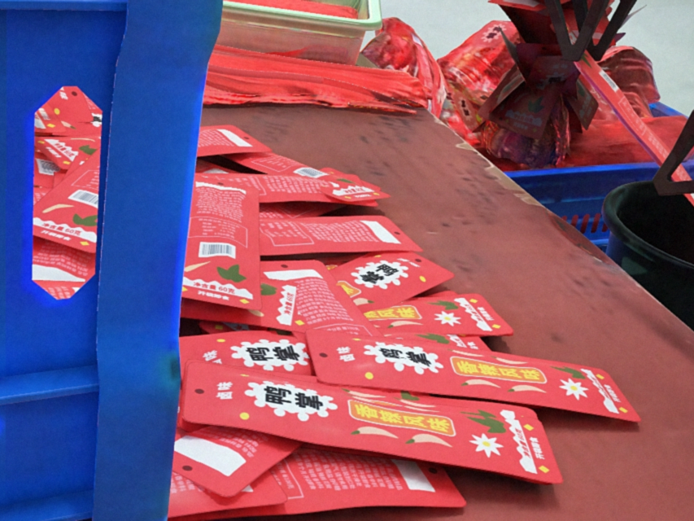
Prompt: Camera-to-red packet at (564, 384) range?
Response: 76.3 centimetres

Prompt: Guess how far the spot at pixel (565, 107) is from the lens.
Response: 145.9 centimetres

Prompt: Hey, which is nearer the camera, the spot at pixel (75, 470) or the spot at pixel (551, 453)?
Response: The spot at pixel (75, 470)

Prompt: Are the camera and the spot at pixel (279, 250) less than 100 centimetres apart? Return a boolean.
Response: True

